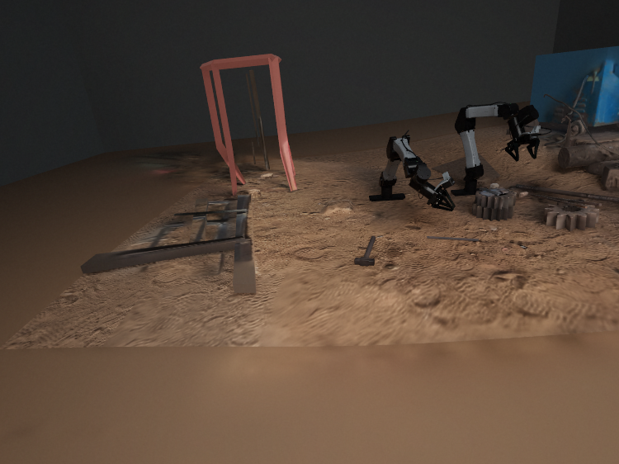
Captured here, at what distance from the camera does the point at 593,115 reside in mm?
2169

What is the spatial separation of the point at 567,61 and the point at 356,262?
2.014m

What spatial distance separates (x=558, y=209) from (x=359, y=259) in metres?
0.904

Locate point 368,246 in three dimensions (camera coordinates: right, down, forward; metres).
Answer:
(0.243, 0.060, 1.537)

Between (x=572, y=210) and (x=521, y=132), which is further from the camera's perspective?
(x=521, y=132)

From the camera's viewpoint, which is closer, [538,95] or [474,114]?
[474,114]

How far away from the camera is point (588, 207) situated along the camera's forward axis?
1.552m

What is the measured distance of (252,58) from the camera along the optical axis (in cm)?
216.4

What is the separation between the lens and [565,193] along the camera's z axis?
5.834 feet

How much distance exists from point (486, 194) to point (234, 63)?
155.8 cm

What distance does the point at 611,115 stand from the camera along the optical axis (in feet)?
7.129

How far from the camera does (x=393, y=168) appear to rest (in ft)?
6.288

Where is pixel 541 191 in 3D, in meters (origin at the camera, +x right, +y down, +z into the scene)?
(1.187, -0.208, 1.906)

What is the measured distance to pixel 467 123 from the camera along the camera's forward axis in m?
1.964

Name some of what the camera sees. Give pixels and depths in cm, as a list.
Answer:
- grey-brown gear [510,201]: 168.0 cm
- grey-brown cylinder [579,156]: 194.2 cm
- long thin metal rod [616,201]: 155.9 cm

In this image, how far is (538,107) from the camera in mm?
2531

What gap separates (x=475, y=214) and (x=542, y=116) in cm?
126.8

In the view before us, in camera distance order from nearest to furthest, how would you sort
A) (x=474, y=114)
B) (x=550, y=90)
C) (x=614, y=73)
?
(x=474, y=114), (x=614, y=73), (x=550, y=90)
